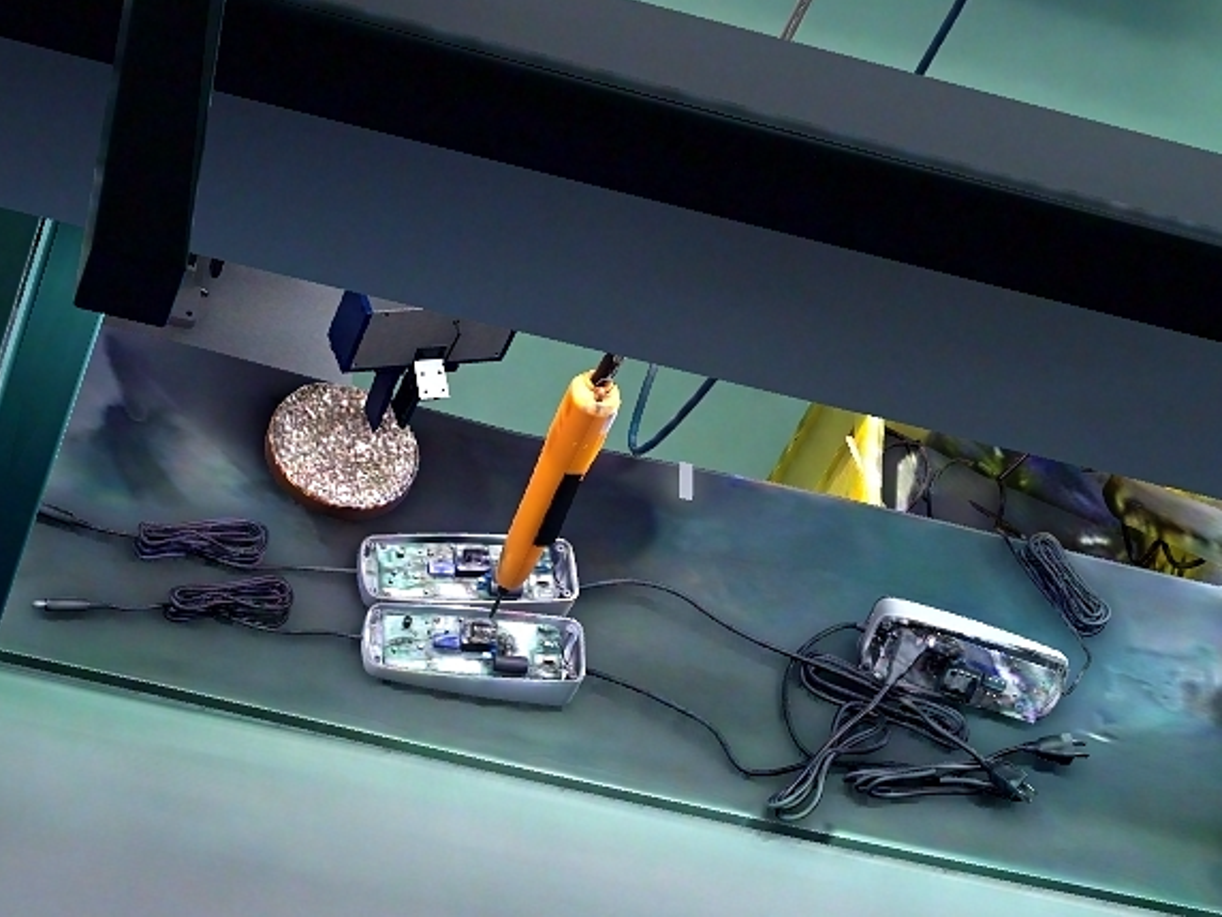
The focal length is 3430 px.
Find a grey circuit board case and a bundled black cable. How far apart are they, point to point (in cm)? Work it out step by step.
Grey circuit board case: pixel (464, 573), depth ≈ 299.6 cm
Bundled black cable: pixel (819, 770), depth ≈ 299.5 cm
Difference across the image ≈ 35.3 cm
Depth difference = 299.6 − 299.5 = 0.1 cm
Total distance = √(difference across the image² + depth difference²) = √(35.3² + 0.1²) = 35.3 cm
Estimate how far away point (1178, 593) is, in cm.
329.4
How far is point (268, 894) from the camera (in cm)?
279.6
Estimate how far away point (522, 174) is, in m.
1.546
